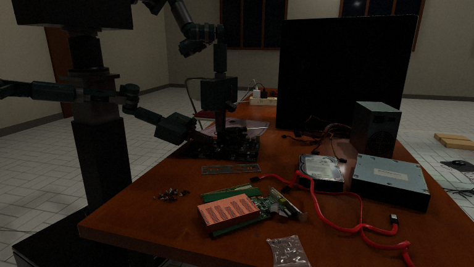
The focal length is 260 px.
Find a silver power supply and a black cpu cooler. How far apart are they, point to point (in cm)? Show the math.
Silver power supply: at (375, 125), depth ≈ 76.0 cm
Black cpu cooler: at (224, 137), depth ≈ 81.4 cm
Offset in the image plane ≈ 45.2 cm
Depth offset = 81.4 − 76.0 = 5.4 cm
Total distance = √(offset in the image plane² + depth offset²) = √(45.2² + 5.4²) = 45.5 cm
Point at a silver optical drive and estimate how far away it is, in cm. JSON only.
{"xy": [376, 186], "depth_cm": 56.4}
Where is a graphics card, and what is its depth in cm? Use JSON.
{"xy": [224, 216], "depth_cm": 47.6}
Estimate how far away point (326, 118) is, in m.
0.98
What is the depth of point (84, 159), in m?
1.00
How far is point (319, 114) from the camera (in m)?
0.99
